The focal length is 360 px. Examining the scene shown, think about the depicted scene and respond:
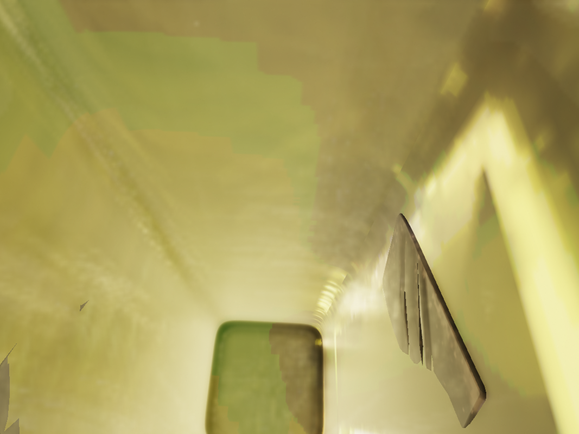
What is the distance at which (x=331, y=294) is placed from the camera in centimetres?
13.9

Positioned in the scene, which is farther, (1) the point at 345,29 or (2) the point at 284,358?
(2) the point at 284,358

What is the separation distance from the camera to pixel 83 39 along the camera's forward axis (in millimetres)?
46

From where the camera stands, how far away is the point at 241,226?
0.09 metres

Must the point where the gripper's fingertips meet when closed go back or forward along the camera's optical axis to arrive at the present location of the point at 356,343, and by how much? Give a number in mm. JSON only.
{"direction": "forward", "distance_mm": 28}

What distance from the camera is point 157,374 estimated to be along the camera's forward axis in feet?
0.33

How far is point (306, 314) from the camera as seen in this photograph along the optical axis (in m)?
0.18

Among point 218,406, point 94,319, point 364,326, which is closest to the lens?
point 94,319

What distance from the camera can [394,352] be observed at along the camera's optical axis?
0.242 feet

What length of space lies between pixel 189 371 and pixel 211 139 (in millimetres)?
108

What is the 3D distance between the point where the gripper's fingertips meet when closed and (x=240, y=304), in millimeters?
92

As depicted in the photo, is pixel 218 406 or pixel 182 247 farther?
pixel 218 406

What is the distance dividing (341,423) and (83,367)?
3.89 inches

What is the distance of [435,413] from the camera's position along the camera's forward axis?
54 millimetres

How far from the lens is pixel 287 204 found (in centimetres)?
8.3

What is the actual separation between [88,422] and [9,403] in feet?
0.08

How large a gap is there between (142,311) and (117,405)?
21 millimetres

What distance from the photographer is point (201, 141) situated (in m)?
0.07

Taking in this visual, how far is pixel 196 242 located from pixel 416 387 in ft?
0.22

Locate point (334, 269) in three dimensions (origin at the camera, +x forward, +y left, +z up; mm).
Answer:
(118, -15, -17)

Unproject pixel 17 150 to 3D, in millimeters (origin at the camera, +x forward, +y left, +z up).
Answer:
(44, 35, 9)

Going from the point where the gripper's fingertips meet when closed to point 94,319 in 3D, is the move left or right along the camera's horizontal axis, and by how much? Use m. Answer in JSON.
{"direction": "left", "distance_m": 0.029}

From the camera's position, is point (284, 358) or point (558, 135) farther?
point (284, 358)

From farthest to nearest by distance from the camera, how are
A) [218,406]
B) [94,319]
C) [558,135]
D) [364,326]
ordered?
[218,406]
[364,326]
[94,319]
[558,135]

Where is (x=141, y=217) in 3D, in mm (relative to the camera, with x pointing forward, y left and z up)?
(81, 34, 0)

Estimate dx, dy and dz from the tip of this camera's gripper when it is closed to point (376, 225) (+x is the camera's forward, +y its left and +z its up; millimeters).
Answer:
(3, -27, 4)
